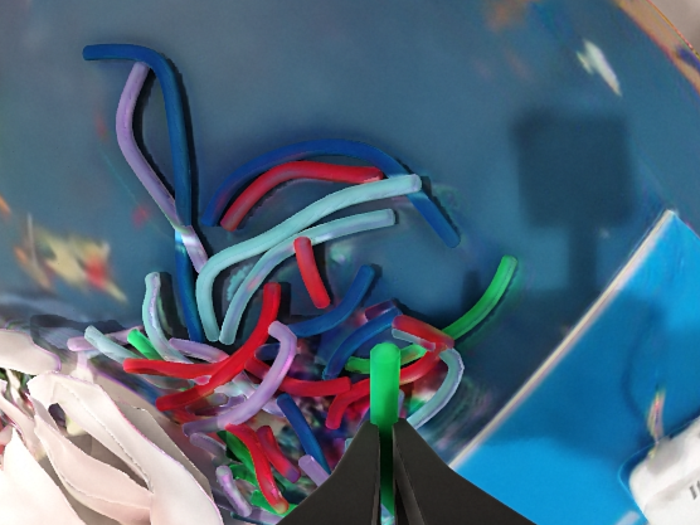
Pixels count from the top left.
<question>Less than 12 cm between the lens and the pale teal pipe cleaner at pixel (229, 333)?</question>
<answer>Nope</answer>
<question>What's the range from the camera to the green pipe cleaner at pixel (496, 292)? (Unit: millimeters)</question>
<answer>188 mm</answer>
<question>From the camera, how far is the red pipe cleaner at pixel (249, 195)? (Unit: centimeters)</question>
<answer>18 cm</answer>
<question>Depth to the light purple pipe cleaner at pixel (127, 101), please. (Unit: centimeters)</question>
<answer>16 cm</answer>
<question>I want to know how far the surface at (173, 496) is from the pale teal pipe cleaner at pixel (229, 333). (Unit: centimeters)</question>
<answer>7 cm</answer>
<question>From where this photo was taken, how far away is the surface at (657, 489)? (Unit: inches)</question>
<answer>8 in</answer>
